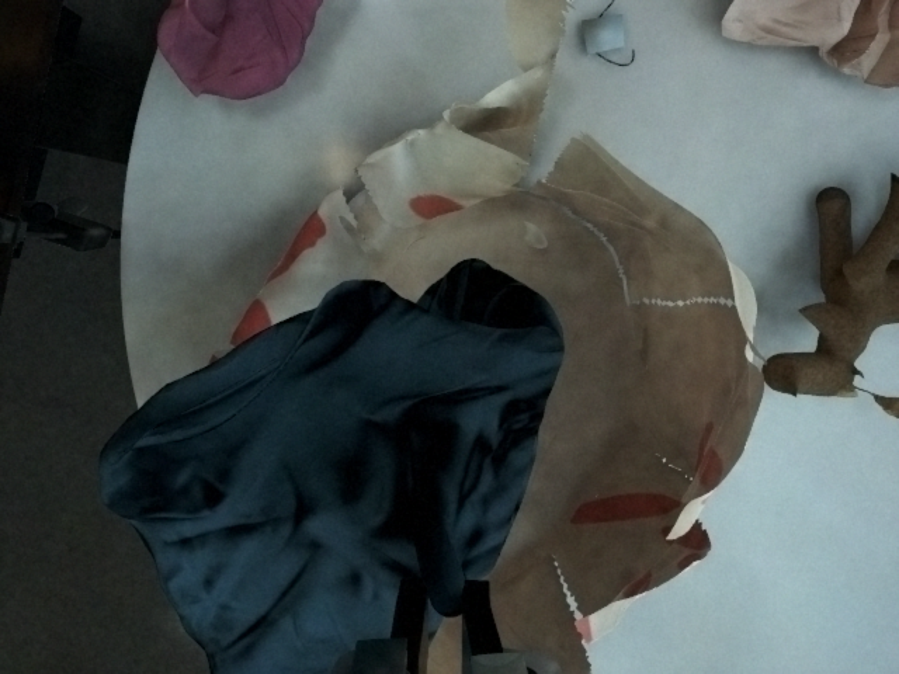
- How far is the brown branching toy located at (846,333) from the fingertips, broken down into sideways, up-down and forward-back?
- Right 11.7 inches, up 1.1 inches, forward 12.5 inches
